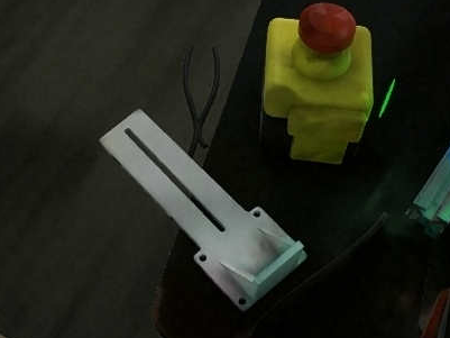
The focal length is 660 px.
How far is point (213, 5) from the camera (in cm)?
161.2
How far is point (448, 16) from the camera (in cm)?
53.0
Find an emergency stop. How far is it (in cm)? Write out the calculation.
Position in the image: (301, 96)
Edge pixels: (262, 78), (372, 86)
Apparent size = sqrt((372 - 262)**2 + (86 - 78)**2) = 110 px
True size ~ 7.0 cm
Distance from the camera = focal length * true size / apparent size = 660 * 7.0 / 110 = 42.0 cm
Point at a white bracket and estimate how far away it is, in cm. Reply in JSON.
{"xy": [238, 275], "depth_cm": 42.1}
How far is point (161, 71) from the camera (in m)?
1.528
